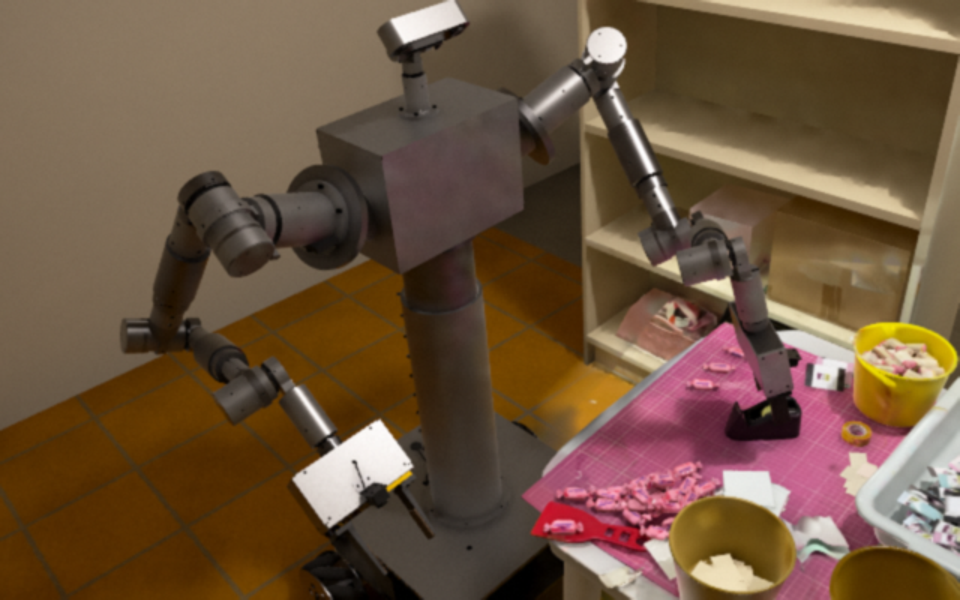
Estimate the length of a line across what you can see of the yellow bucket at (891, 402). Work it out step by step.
Real size: about 17.8 cm
Edge pixels: (905, 324), (905, 427)
Size in the image = 427 - 324 = 103 px
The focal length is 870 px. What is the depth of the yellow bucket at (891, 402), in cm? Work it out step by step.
Depth = focal length * real size / size in the image = 870 * 17.8 / 103 = 150.3 cm
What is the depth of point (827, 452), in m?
1.412
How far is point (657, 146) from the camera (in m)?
2.212
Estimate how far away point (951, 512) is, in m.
1.233
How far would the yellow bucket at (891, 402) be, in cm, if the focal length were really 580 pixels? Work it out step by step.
Depth = focal length * real size / size in the image = 580 * 17.8 / 103 = 100.2 cm
